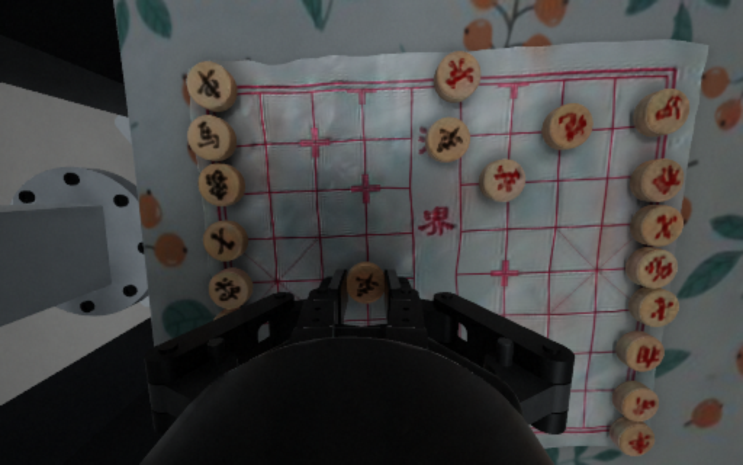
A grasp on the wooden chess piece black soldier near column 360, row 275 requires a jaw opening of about 0.9 inches.
